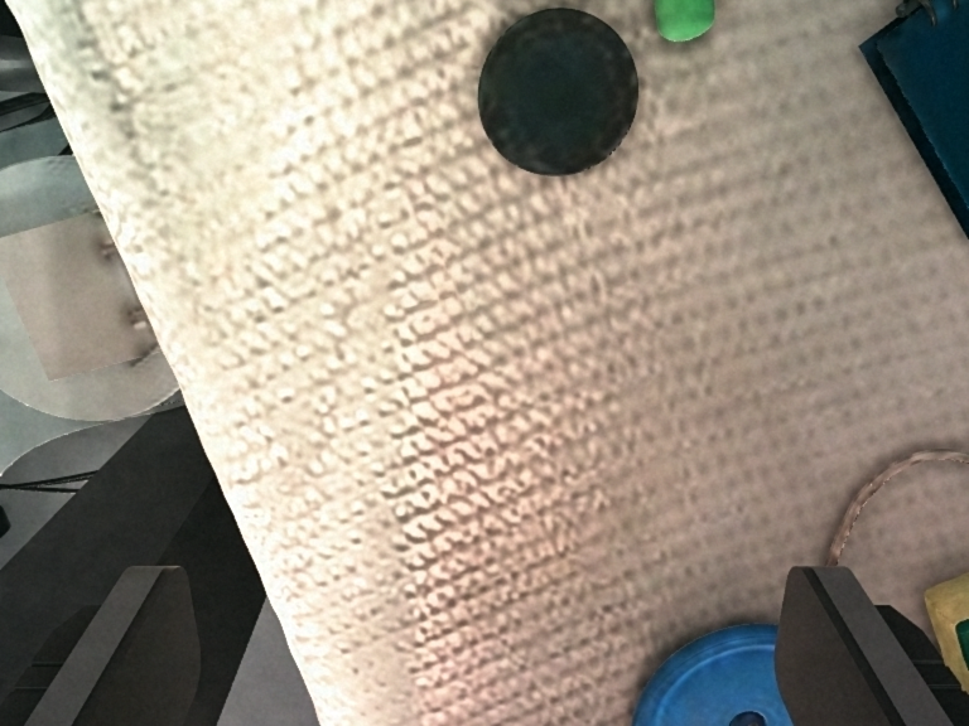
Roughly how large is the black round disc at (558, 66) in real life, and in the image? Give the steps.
Physical span ≈ 5.8 cm
Opposite edges: (558, 7), (558, 176)
Span in pixels = 176 - 7 = 169 px
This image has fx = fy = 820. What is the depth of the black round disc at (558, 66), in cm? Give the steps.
Depth = focal length · physical span / span in pixels = 820 · 5.8 / 169 = 28.1 cm
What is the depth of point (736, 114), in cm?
30.9
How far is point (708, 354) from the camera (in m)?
0.336
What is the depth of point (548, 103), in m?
0.301
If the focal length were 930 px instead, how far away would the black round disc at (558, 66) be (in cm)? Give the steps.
Depth = focal length · physical span / span in pixels = 930 · 5.8 / 169 = 31.9 cm
